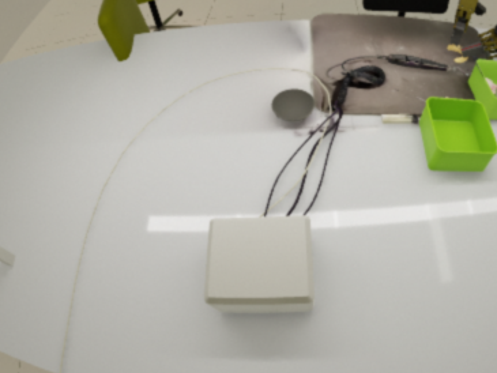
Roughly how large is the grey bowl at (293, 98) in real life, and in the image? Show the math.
True size ≈ 9.0 cm
Opposite edges: (270, 105), (314, 105)
Apparent size = 314 − 270 = 44 px
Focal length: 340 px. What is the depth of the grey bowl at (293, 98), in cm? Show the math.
Distance from the camera = focal length × true size ÷ apparent size = 340 × 9.0 ÷ 44 = 69.5 cm
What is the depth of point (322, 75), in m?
0.777
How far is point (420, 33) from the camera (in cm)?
87.6
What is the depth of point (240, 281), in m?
0.432
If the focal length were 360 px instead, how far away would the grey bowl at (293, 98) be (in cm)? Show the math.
Distance from the camera = focal length × true size ÷ apparent size = 360 × 9.0 ÷ 44 = 73.6 cm
